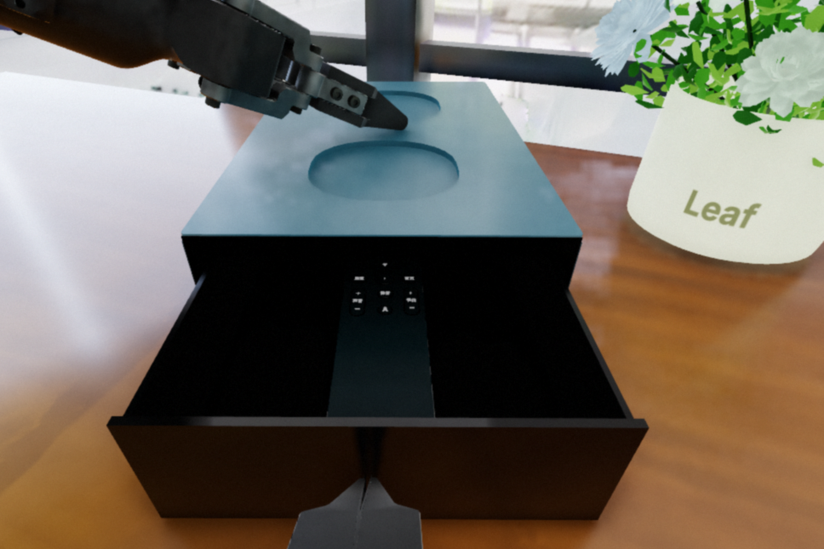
the white pot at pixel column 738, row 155 side relative to gripper (left/right)	right
gripper move toward pixel column 508, row 292	right 2.7 in, up 2.1 in, forward 4.3 in
offset from gripper axis to pixel column 775, row 235	right 8.3 in, up 3.2 in
sideways alignment to pixel column 751, row 225	right 7.8 in
gripper line to pixel column 751, row 225, vertical (wrist cam)	up 3.4 in
camera depth of the white pot	9.3 in
Wrist-cam up/down from the gripper axis toward the white pot	up
